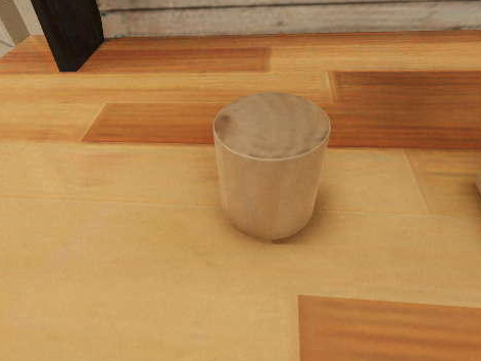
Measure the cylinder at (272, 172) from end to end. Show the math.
Actual size ~ 4.0 cm
Edges: (272, 92), (272, 239)
Size in the image = 239 - 92 = 147 px
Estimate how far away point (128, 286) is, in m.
0.083
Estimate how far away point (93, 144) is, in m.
0.125
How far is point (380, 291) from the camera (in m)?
0.078
